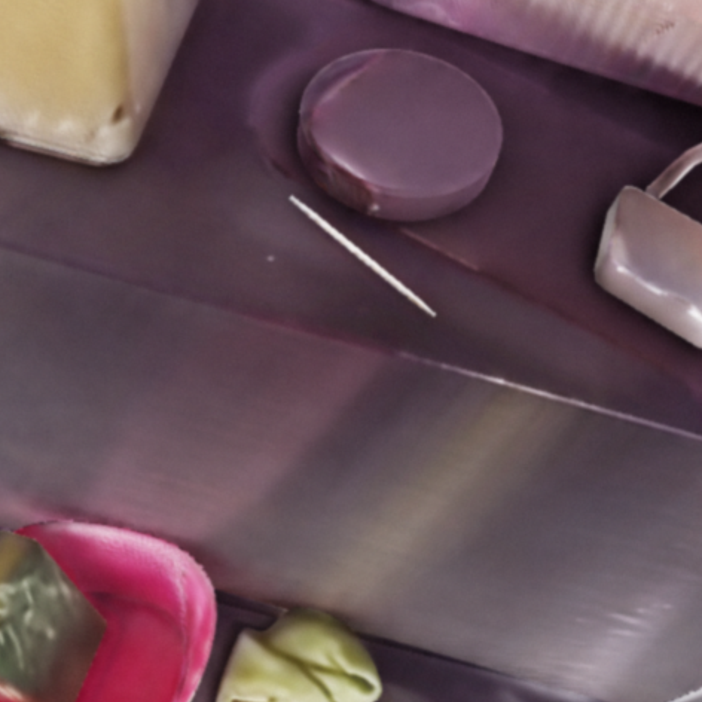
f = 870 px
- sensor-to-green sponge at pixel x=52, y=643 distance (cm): 43.2
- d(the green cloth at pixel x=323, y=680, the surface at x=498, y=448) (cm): 23.1
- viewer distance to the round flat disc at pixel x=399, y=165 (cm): 28.7
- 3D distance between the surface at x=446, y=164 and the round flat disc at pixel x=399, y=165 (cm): 1.6
